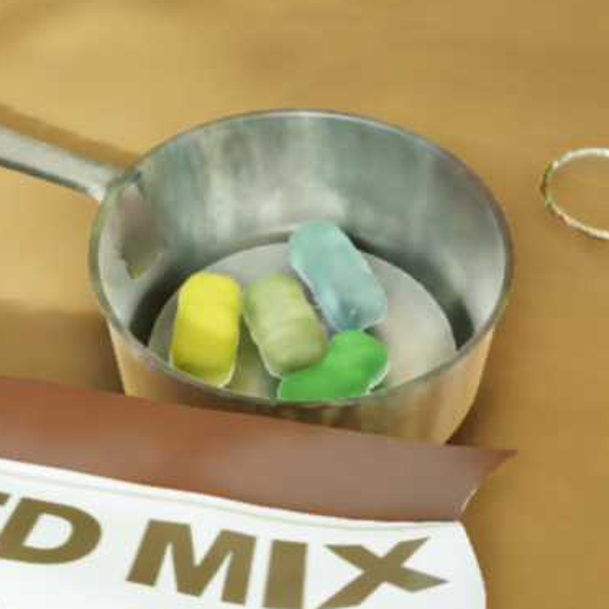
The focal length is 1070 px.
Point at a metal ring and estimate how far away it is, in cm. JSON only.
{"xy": [562, 220], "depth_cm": 21.6}
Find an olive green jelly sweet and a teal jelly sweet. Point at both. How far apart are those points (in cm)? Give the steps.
Olive green jelly sweet: at (299, 338), depth ≈ 17.4 cm
Teal jelly sweet: at (365, 306), depth ≈ 18.3 cm
Offset across the image ≈ 1.2 cm
Depth offset = 18.3 − 17.4 = 0.9 cm
Distance = √(offset across the image² + depth offset²) = √(1.2² + 0.9²) = 1.5 cm
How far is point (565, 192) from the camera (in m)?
0.23
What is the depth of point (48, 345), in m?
0.19
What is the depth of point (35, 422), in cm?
13.1
